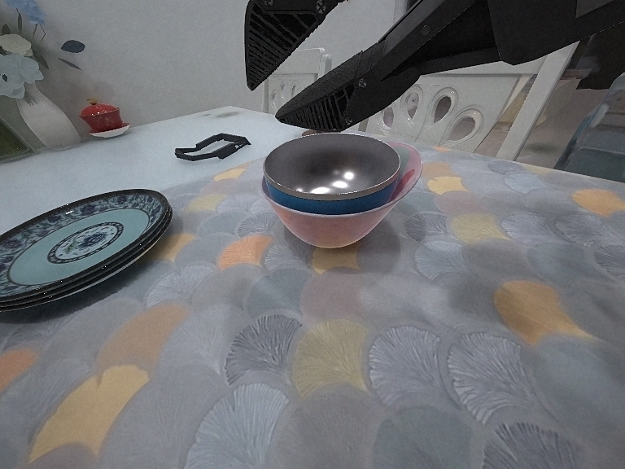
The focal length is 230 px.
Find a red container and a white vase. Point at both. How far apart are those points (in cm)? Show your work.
Red container: at (99, 109), depth ≈ 67.4 cm
White vase: at (58, 129), depth ≈ 64.6 cm
Offset across the image ≈ 11.7 cm
Depth offset = 67.4 − 64.6 = 2.8 cm
Straight-line distance = √(offset across the image² + depth offset²) = √(11.7² + 2.8²) = 12.0 cm
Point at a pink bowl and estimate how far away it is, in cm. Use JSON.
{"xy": [408, 175], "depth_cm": 19.7}
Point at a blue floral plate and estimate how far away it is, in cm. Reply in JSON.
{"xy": [72, 242], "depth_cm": 25.4}
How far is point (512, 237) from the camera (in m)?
0.218
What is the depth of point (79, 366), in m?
0.160
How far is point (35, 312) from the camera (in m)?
0.202
